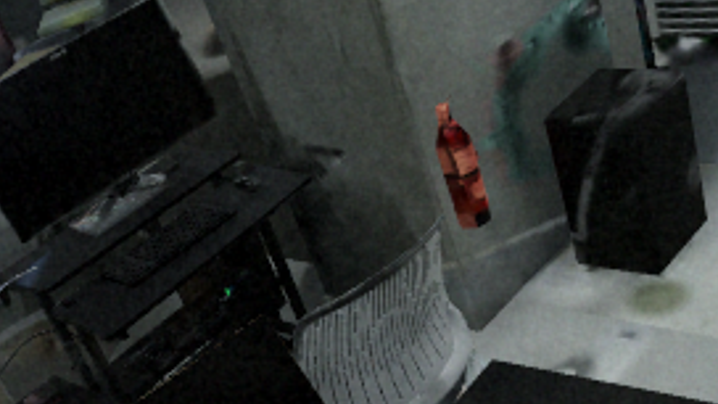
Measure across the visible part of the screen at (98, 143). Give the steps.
Actual size ≈ 52.5 cm
Edge pixels: (47, 53), (137, 210)
Apparent size = √((137 − 47)² + (210 − 53)²) = 181 px
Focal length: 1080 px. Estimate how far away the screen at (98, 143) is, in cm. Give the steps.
Distance from the camera = focal length × actual size / apparent size = 1080 × 52.5 / 181 = 313.3 cm
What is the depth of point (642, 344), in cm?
317.8
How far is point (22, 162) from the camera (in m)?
3.046
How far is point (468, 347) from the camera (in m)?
2.562
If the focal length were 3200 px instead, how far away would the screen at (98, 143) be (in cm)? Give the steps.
Distance from the camera = focal length × actual size / apparent size = 3200 × 52.5 / 181 = 928.2 cm
